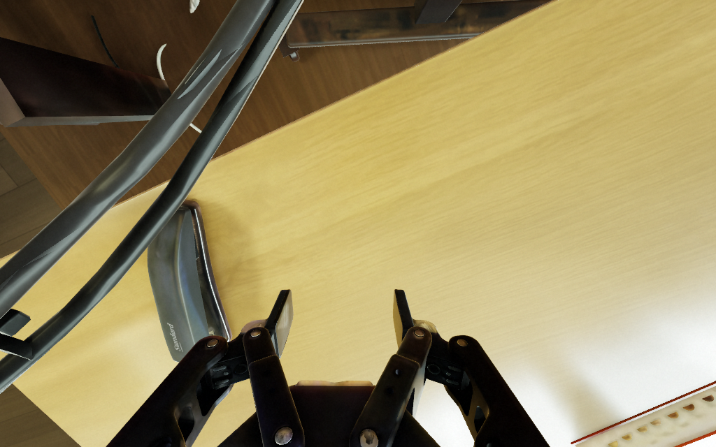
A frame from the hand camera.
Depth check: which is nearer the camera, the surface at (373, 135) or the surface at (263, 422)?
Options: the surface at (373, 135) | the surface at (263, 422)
the surface at (263, 422)
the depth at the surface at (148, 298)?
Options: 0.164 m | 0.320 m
0.320 m
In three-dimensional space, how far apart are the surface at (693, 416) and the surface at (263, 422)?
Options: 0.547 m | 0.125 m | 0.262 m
0.547 m
